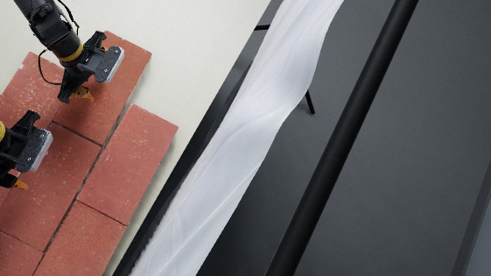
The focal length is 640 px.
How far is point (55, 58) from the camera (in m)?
1.457
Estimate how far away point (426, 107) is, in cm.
244.1
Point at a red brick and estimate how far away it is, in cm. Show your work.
Pixel: (73, 247)
Opposite edges: (54, 238), (106, 265)
Apparent span = sqrt((106 - 54)^2 + (265 - 238)^2) = 59 px
Actual span: about 11.8 cm
Distance from the camera = focal length * actual span / apparent span = 640 * 11.8 / 59 = 128.0 cm
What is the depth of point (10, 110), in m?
1.347
